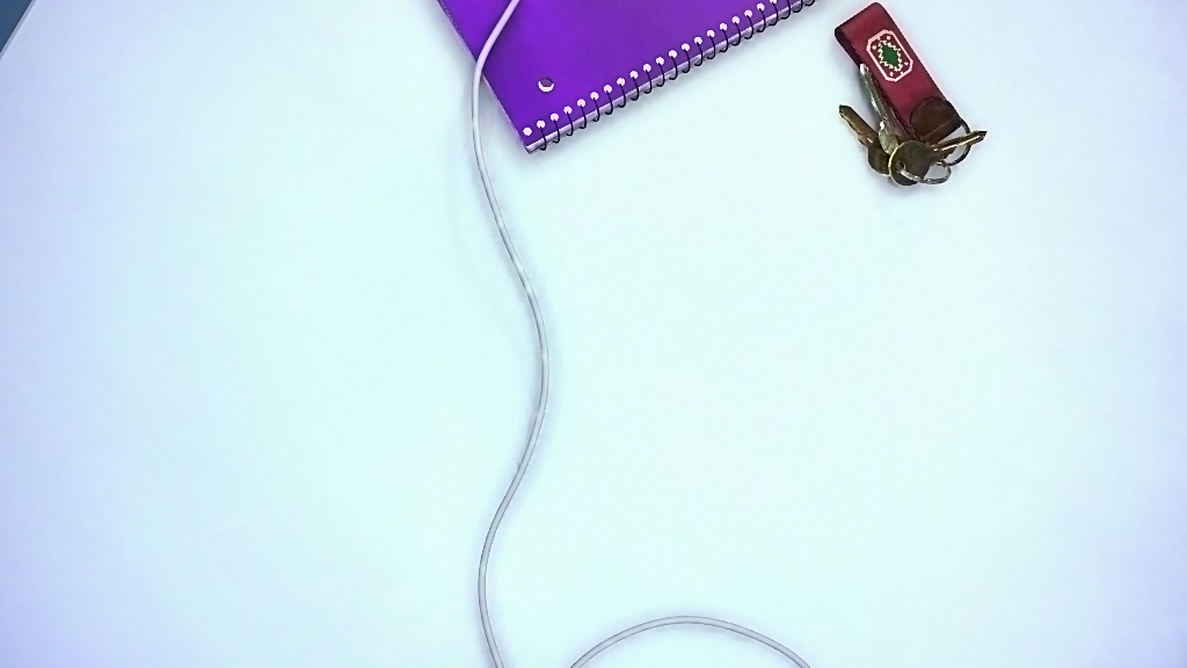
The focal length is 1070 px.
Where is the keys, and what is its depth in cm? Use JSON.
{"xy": [902, 155], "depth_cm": 56.6}
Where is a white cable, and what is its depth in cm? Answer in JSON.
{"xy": [504, 19], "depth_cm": 54.4}
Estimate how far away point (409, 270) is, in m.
0.54
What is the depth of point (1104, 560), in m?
0.57
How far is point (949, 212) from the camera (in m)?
0.58
